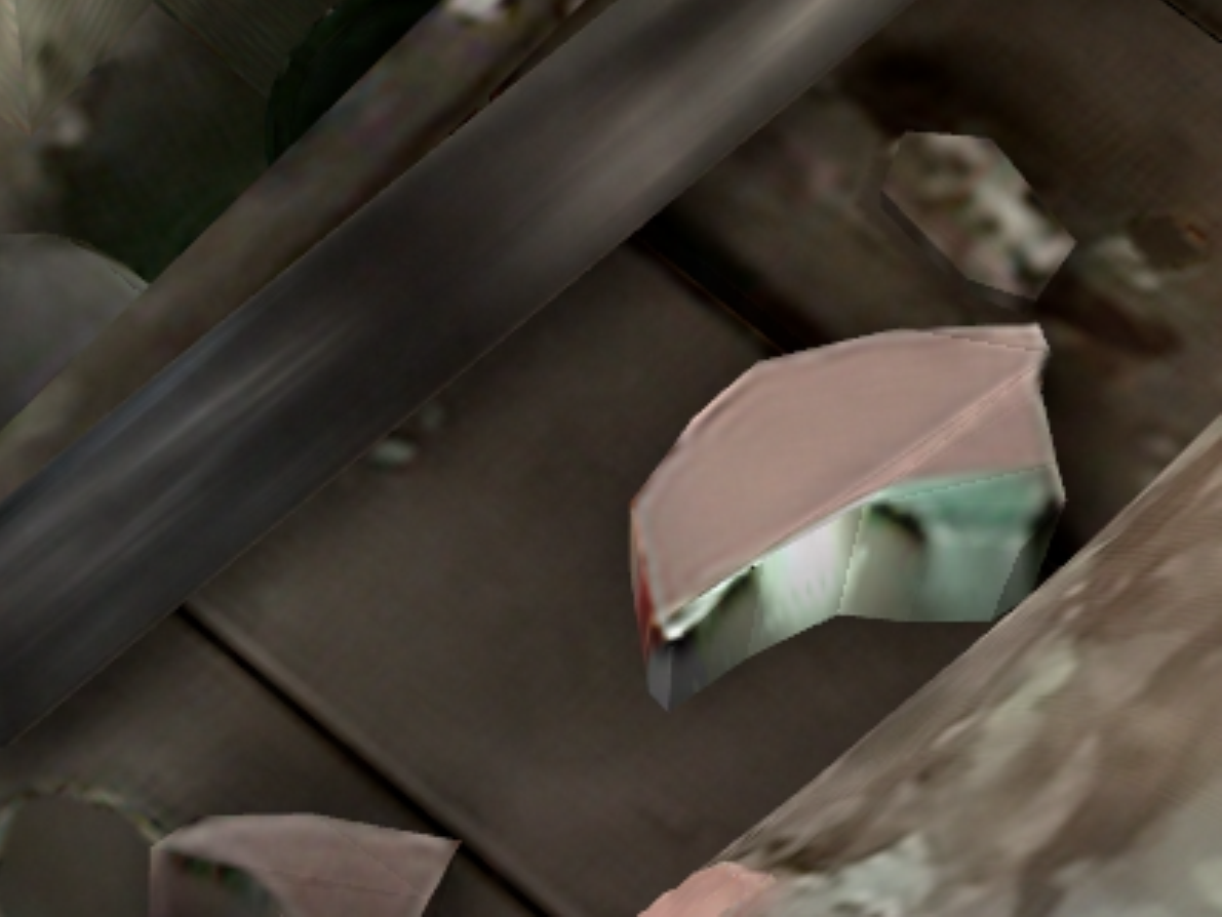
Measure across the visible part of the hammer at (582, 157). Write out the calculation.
Real size ≈ 2.7 cm
Endpoints: (517, 80), (640, 224)
Size in pixels = √((640 - 517)² + (224 - 80)²) = 189 px
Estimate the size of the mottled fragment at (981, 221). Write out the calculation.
Real size ≈ 3.1 cm
Endpoints: (901, 138), (1043, 286)
Size in pixels = √((1043 - 901)² + (286 - 138)²) = 205 px
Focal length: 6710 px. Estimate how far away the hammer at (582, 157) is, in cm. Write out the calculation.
Distance from the camera = focal length · real size / size in pixels = 6710 · 2.7 / 189 = 95.9 cm
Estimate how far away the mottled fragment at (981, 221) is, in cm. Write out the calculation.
Distance from the camera = focal length · real size / size in pixels = 6710 · 3.1 / 205 = 101.5 cm
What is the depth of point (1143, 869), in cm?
70.5
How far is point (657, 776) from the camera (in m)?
0.946
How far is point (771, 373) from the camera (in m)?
0.963
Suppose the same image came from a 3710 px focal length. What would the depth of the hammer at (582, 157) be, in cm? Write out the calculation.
Distance from the camera = focal length · real size / size in pixels = 3710 · 2.7 / 189 = 53.0 cm
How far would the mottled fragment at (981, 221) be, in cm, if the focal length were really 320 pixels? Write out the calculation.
Distance from the camera = focal length · real size / size in pixels = 320 · 3.1 / 205 = 4.8 cm
